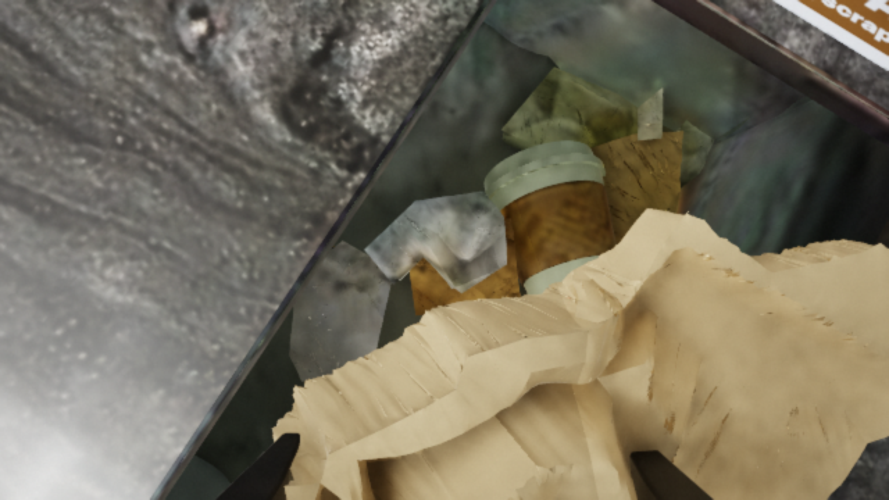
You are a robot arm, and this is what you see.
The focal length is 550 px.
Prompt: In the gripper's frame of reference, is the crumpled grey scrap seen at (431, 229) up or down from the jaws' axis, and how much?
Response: 49 millimeters down

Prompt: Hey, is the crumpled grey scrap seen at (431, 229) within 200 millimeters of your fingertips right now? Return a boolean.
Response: false

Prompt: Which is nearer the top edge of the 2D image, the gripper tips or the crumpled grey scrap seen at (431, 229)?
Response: the crumpled grey scrap seen at (431, 229)

